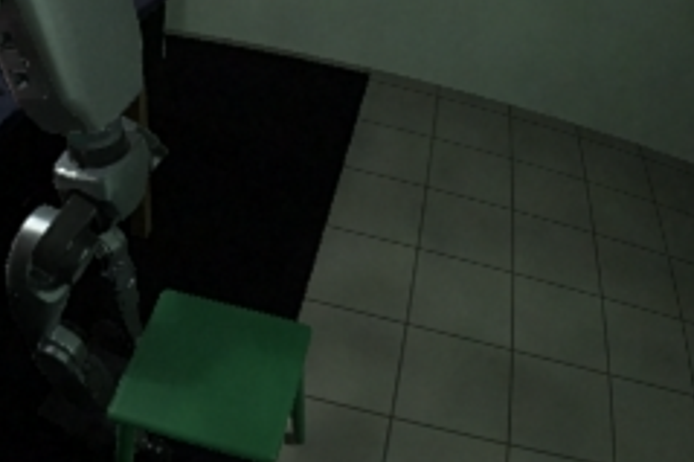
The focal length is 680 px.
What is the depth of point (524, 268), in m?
2.003
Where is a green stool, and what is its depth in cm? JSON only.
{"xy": [201, 387], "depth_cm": 108.0}
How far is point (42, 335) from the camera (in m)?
1.123
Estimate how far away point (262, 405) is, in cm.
107.3
